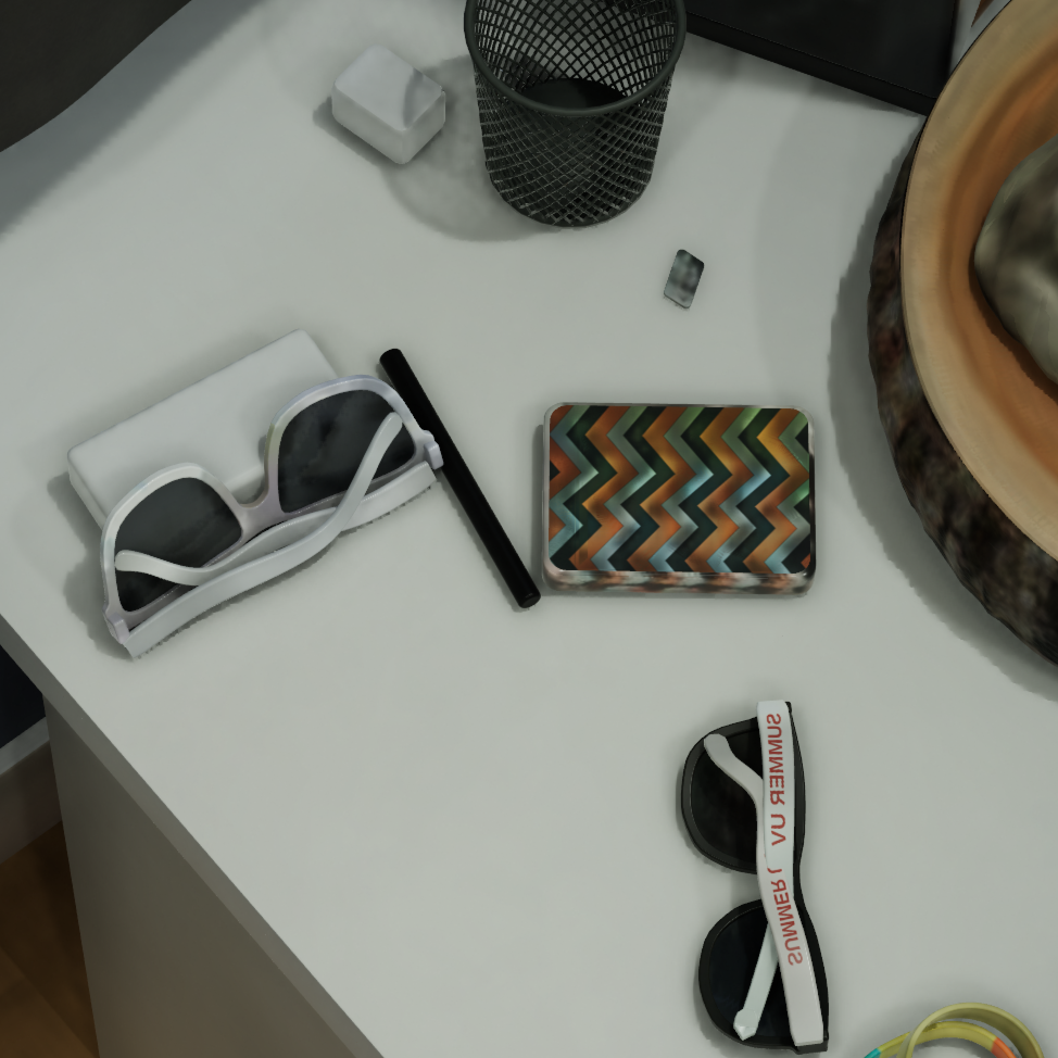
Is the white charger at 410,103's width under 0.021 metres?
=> Nope
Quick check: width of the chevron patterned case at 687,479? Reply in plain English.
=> The span of the chevron patterned case at 687,479 from edge to edge is 0.11 metres.
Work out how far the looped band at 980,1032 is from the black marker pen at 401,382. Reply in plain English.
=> A straight line from the looped band at 980,1032 to the black marker pen at 401,382 would be 0.36 metres long.
